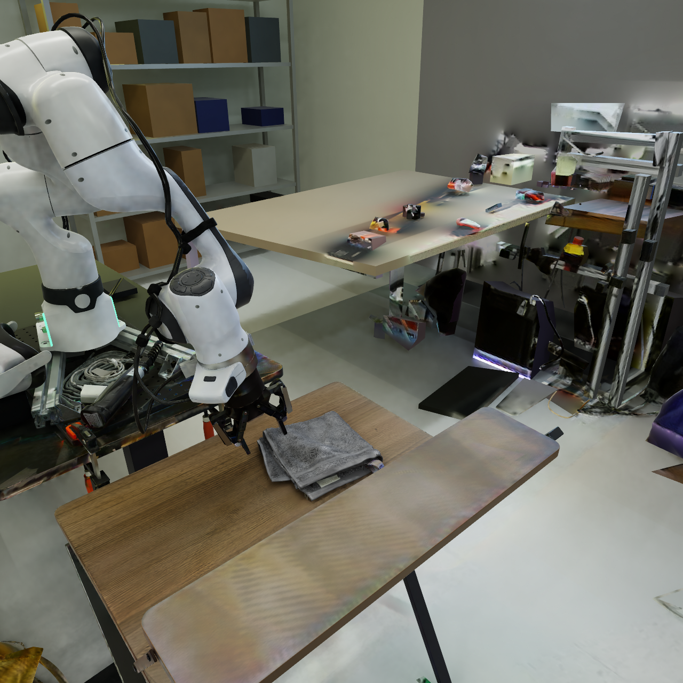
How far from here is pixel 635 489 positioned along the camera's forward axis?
198.3cm

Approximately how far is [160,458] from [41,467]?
0.924 feet

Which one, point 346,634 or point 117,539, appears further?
point 346,634

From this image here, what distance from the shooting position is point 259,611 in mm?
610

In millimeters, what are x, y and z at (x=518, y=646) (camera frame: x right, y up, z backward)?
(462, -797, -1458)

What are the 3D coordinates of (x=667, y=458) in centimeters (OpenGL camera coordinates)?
(124.6, -44.6, -213.5)

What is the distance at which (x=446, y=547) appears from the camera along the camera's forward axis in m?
1.753

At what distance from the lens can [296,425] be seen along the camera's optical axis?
1089 mm

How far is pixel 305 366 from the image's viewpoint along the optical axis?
2793 millimetres

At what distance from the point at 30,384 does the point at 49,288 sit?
228mm

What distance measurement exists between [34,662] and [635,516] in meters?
1.767

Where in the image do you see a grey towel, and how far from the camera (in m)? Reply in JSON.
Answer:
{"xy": [300, 456], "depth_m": 1.013}

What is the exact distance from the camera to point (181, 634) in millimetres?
586

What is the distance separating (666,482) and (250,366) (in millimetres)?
1795

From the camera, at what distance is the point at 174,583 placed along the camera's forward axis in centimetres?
79.6

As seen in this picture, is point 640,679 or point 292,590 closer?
point 292,590

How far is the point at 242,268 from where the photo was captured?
931 mm

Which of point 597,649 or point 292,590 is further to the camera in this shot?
point 597,649
